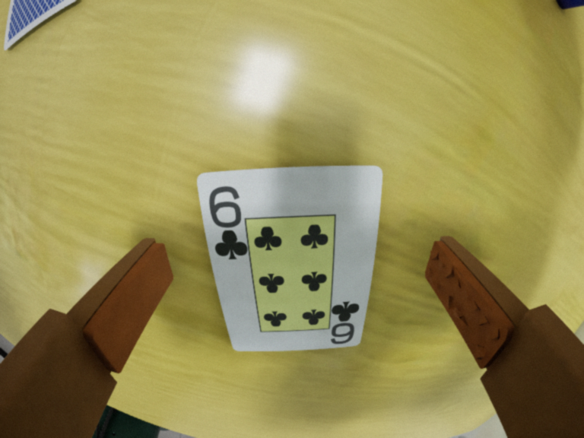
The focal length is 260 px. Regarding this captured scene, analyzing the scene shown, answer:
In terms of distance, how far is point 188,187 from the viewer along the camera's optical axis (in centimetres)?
8.3

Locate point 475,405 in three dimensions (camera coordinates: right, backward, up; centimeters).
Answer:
(20.3, -17.9, -20.6)

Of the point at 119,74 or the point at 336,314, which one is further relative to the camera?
the point at 336,314

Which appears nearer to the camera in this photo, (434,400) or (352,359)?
(352,359)

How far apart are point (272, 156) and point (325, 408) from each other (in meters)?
0.166

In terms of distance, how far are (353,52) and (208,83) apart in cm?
4.6

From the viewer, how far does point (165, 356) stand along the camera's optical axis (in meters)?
0.118

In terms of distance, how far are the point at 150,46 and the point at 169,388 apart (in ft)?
0.620

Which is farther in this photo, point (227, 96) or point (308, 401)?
point (308, 401)

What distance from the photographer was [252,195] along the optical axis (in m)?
0.083

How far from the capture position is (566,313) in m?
0.133

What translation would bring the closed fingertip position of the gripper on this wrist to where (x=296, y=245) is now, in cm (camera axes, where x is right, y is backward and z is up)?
(0.0, -2.5, 0.2)

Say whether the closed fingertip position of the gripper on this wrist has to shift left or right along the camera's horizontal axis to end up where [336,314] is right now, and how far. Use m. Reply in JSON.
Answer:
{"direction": "right", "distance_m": 0.017}

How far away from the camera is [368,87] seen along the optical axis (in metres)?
0.072

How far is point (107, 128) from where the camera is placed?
7.3cm

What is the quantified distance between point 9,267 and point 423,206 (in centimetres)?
24.6

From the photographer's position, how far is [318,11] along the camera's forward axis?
2.44 inches

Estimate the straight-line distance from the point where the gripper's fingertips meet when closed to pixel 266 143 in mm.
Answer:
39

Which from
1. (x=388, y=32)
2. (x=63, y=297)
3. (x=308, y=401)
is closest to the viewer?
(x=388, y=32)

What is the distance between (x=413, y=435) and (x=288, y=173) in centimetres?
30.7

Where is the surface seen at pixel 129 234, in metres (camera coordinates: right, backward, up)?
(-0.065, -0.089, -0.006)

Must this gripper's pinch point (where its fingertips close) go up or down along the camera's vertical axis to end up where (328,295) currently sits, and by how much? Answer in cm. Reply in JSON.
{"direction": "down", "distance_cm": 1.9}

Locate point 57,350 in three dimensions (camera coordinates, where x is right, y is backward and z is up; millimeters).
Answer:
(-38, -25, -21)

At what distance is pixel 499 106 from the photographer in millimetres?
72

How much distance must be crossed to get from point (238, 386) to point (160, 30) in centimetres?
17.6

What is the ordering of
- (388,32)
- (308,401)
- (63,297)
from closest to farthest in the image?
(388,32), (63,297), (308,401)

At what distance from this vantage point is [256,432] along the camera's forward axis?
160mm
